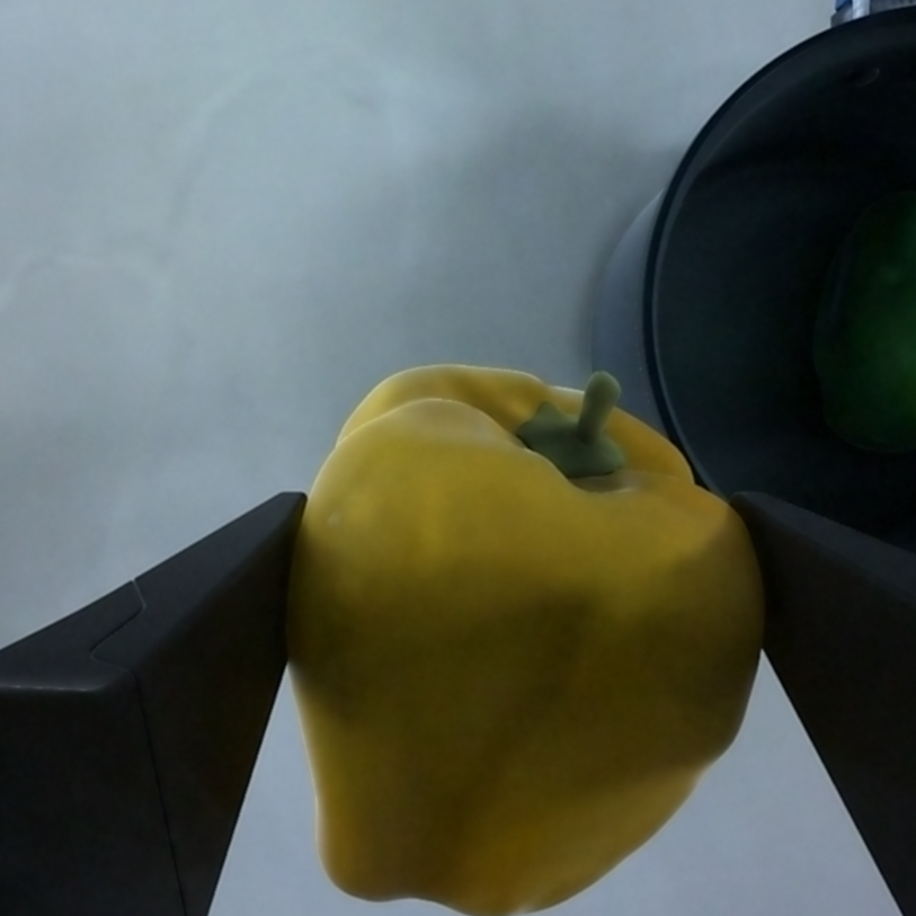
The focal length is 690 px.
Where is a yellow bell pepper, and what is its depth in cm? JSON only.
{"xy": [519, 556], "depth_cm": 8.4}
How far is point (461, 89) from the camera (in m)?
0.27
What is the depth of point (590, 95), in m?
0.27
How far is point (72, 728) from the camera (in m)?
0.05
